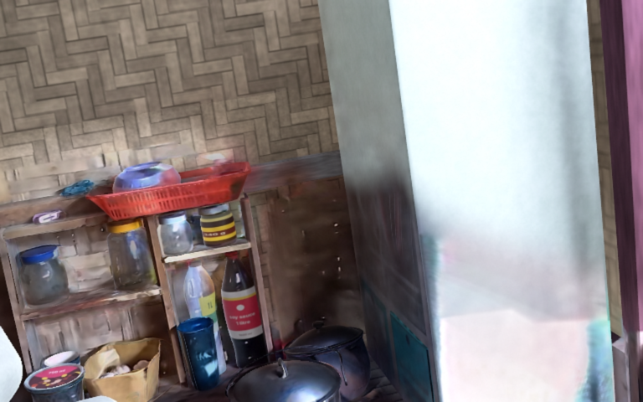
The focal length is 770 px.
Give me the depth of the blue tumbler at (203, 368). Report lengths in cm. Number only.
Answer: 167
Check whether the distance from the camera to the glass jar at (175, 242) exceeds 300 centimeters.
Answer: No.
please estimate depth for pixel (547, 74)
Report lengths in cm. Number only.
Answer: 126
Estimate depth: the violet bowl at (152, 178). Report lengths in cm. Number only.
Answer: 155
Kindly provide the distance between the blue tumbler at (203, 368) and the violet bowl at (152, 178). Report lengths in cm. Number only.
Answer: 43
How far away from the viewer does pixel (389, 96) sit? Report lengths in cm. Number only.
Answer: 126
